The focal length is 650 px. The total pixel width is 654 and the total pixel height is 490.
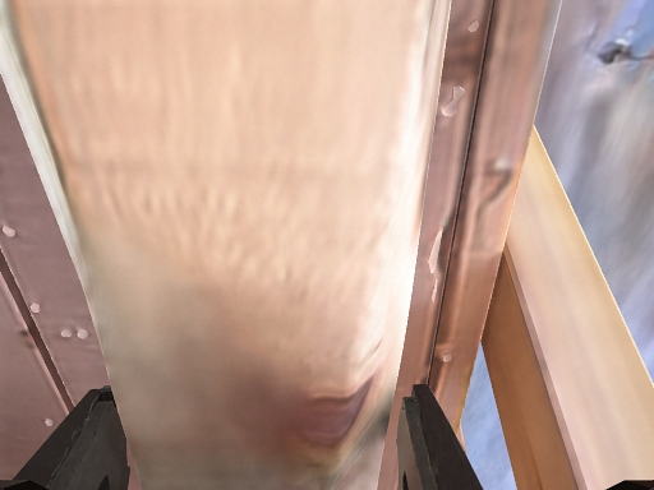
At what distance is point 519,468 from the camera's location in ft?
0.686

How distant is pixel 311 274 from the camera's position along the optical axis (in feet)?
0.246

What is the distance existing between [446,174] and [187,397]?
0.398ft

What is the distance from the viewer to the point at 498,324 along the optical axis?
9.11 inches

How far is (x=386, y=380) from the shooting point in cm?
10.3

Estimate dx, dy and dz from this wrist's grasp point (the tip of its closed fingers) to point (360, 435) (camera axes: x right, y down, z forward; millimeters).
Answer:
(17, 2, -9)

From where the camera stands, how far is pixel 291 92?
0.059 m

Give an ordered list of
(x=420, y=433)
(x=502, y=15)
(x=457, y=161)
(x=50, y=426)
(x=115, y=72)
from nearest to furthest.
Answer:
(x=115, y=72)
(x=420, y=433)
(x=502, y=15)
(x=457, y=161)
(x=50, y=426)

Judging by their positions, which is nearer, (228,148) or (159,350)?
(228,148)

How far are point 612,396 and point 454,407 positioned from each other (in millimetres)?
115

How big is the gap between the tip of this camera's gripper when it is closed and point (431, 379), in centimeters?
16.8

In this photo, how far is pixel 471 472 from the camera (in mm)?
92

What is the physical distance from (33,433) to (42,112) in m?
0.264

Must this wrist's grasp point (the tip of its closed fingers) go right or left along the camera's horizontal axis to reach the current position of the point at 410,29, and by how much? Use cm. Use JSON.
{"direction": "right", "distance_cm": 1.9}

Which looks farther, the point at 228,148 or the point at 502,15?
the point at 502,15

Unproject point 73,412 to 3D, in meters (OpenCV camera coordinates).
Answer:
(-0.042, 0.028, 0.107)

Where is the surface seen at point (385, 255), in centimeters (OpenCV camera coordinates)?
(0.7, 0.1, 7.5)

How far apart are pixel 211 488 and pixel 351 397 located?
3.6 cm

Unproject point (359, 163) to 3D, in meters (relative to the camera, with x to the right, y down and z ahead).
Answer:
(0.003, -0.008, 0.064)

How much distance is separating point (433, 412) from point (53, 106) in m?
0.074

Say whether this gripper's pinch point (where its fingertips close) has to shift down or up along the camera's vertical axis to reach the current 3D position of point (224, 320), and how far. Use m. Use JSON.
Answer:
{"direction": "up", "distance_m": 0.020}

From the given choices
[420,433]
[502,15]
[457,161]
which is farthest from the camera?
[457,161]

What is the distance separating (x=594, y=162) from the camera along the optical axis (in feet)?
2.718

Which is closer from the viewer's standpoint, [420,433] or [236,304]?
[236,304]

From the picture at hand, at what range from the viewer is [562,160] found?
32.33 inches

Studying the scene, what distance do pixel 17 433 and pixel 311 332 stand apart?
253 mm

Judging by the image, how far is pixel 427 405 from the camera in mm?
108
